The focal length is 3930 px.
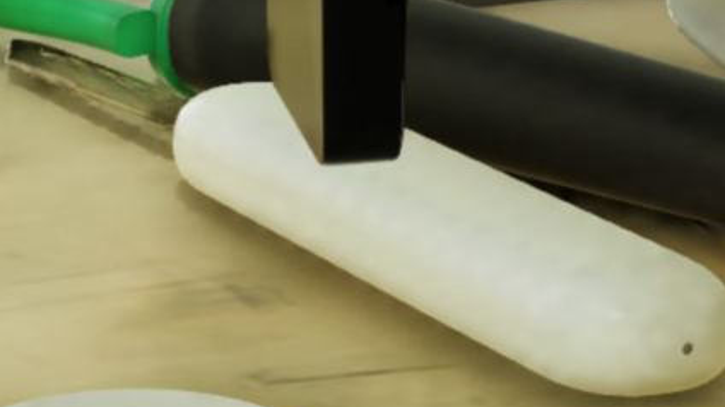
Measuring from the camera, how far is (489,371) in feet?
1.648

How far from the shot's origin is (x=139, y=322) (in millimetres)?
521

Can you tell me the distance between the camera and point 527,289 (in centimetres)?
48.9

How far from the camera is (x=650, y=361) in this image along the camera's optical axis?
0.482m

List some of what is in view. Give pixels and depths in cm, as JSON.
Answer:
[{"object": "white handled peeler", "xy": [585, 279], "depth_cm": 48.6}]

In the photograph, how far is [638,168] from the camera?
54.9 centimetres

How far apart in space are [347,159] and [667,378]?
0.572 ft

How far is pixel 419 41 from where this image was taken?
0.576 meters

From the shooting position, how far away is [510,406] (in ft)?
1.611

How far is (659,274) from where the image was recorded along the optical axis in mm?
488

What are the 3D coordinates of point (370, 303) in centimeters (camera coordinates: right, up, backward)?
(0.1, -1.3, -52.7)

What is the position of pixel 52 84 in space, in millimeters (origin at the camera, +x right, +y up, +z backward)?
(-48, 19, -613)

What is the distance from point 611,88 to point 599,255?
0.067 metres
